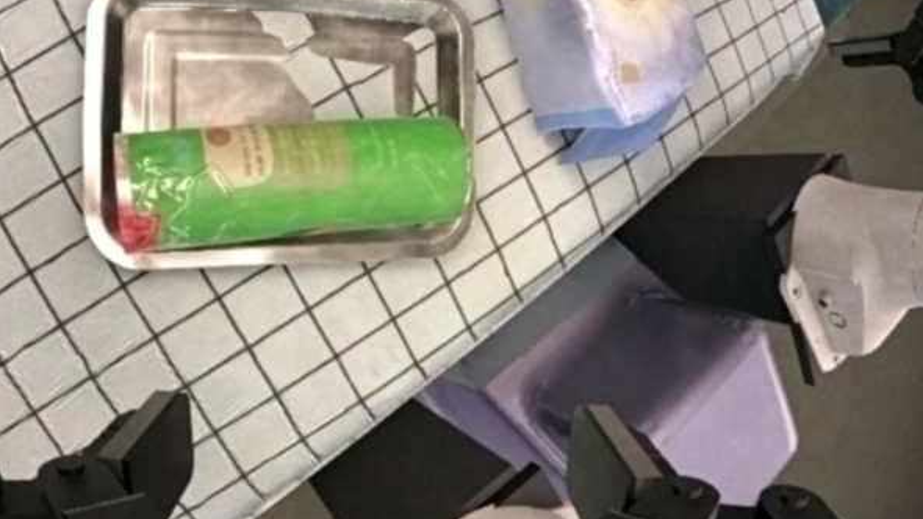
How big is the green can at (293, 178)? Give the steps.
Actual size ≈ 19.3 cm
Endpoints: (131, 192), (472, 164)
Size in pixels = sqrt((472 - 131)^2 + (192 - 164)^2) = 342 px
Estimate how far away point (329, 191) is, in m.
0.363
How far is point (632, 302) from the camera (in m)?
0.712
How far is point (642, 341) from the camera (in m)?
0.644
